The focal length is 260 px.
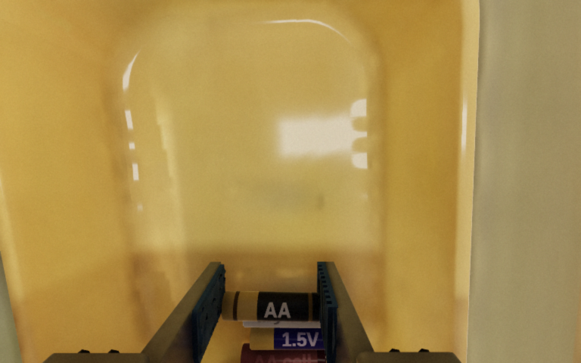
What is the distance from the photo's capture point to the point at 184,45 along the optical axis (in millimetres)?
142

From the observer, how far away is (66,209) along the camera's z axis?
0.114 m

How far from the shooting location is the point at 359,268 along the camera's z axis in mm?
157

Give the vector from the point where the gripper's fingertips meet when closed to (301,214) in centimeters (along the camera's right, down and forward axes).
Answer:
(1.6, -3.5, 1.3)

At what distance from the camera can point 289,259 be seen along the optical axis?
6.17 inches

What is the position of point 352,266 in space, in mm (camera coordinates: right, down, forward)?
(38, 51, 157)

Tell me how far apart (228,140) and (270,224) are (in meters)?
0.055

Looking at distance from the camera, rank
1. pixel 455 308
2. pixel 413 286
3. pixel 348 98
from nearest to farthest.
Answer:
pixel 455 308
pixel 413 286
pixel 348 98

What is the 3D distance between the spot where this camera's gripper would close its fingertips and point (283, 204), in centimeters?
4.3

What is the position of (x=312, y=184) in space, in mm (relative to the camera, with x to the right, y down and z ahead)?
(12, 2, 151)

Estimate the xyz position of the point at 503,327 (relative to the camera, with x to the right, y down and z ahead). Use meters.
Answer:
(0.134, 0.092, 0.164)

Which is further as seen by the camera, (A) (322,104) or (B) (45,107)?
(A) (322,104)

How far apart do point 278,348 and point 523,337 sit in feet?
0.509

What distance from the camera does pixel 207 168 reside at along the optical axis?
0.150 metres

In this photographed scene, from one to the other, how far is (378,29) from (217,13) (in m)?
0.083

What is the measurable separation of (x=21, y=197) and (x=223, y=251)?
3.61 inches

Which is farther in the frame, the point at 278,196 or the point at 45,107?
the point at 278,196

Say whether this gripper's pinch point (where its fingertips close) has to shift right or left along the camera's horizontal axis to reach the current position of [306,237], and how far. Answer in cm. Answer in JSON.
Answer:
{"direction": "right", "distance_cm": 1.9}

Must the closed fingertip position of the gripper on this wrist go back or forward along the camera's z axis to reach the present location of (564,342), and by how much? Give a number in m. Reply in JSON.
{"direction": "forward", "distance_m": 0.025}

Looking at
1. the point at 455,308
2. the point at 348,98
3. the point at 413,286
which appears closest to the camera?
the point at 455,308

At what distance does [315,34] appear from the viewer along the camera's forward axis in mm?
141

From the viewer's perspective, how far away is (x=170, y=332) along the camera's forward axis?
0.283ft

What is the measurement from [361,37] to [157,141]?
0.412ft

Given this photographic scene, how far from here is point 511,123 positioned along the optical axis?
14.9 centimetres

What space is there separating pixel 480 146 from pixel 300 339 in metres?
0.151

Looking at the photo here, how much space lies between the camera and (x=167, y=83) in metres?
0.144

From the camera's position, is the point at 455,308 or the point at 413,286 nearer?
the point at 455,308
